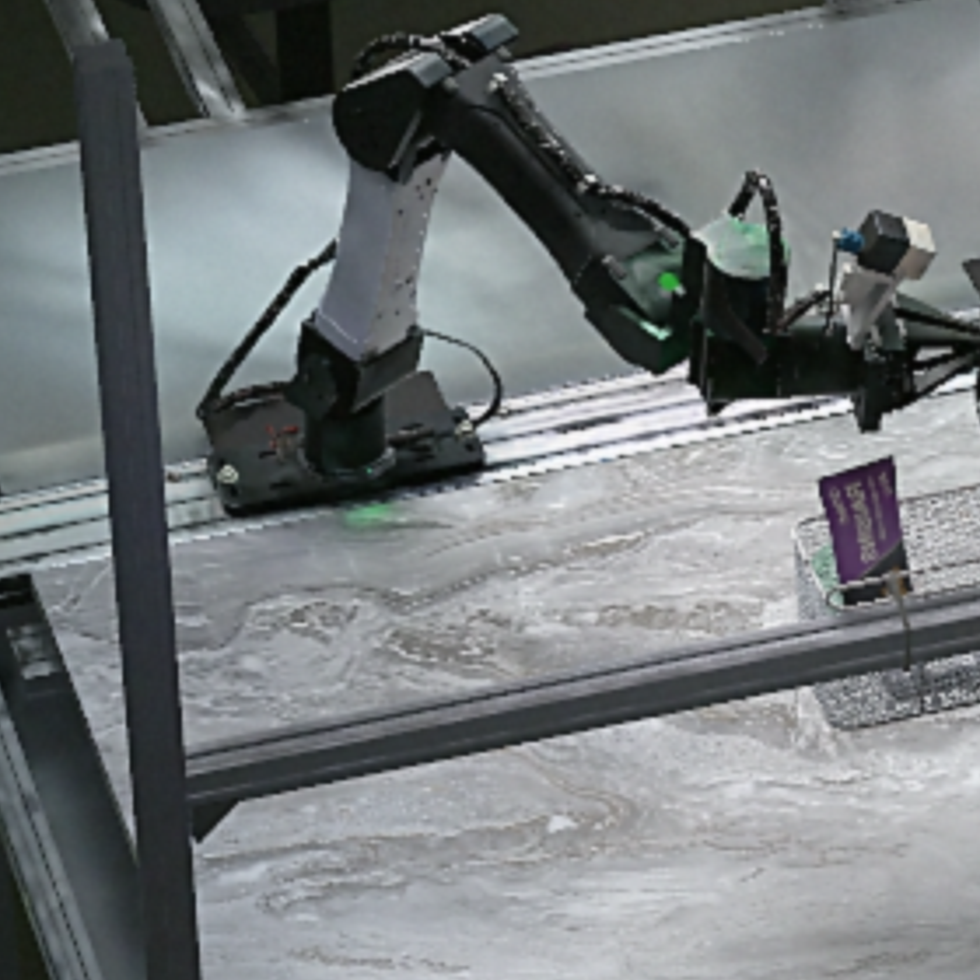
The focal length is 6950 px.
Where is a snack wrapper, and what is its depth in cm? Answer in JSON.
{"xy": [873, 533], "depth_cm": 445.1}
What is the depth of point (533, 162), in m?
4.78
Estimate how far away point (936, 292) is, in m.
5.32
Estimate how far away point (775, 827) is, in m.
4.83
